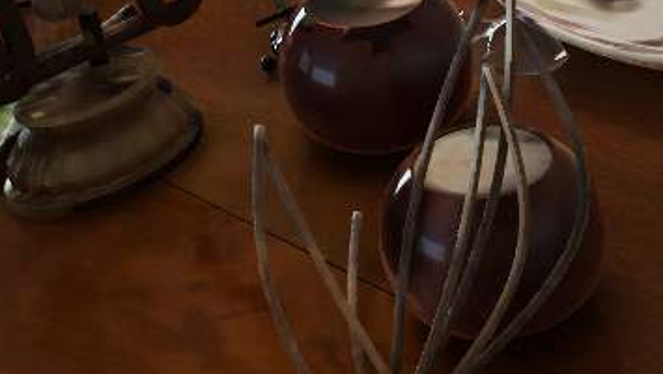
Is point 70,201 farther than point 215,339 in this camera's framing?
Yes

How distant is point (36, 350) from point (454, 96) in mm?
179

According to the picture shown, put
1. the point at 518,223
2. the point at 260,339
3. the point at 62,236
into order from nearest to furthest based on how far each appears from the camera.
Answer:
the point at 518,223
the point at 260,339
the point at 62,236

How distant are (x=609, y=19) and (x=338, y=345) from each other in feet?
0.699

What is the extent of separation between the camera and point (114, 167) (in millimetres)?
753

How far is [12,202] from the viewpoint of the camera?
75.8 centimetres

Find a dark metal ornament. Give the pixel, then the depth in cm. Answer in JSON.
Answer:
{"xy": [129, 139], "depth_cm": 75.6}

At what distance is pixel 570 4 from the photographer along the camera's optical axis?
806 mm

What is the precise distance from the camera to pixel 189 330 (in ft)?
2.234

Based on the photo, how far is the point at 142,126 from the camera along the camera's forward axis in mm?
759

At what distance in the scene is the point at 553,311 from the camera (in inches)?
24.80

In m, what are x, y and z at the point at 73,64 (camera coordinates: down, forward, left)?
(-0.046, 0.759, 0.097)

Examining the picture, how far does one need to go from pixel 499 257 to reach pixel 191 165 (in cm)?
19.0

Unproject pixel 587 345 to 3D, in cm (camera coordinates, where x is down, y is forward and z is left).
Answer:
(5.0, 64.2, -8.1)

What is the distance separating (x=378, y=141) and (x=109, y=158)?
101 mm

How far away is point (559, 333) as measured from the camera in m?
0.649

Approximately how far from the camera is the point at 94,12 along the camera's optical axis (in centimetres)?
75.8

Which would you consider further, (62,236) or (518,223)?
(62,236)
